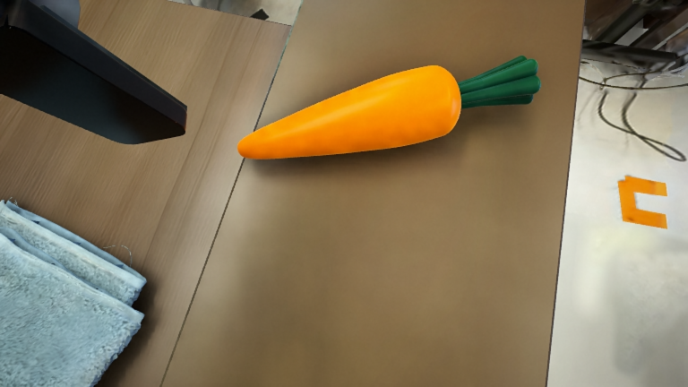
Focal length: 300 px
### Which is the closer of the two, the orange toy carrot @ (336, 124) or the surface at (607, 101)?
The orange toy carrot @ (336, 124)

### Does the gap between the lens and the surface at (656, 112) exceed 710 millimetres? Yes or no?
Yes

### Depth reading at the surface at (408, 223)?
About 133 millimetres

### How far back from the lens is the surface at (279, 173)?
About 140 millimetres

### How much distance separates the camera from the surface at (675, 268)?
About 906 millimetres

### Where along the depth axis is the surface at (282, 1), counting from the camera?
About 1199 millimetres

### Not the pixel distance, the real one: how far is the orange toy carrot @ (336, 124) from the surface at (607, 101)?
About 1341 millimetres

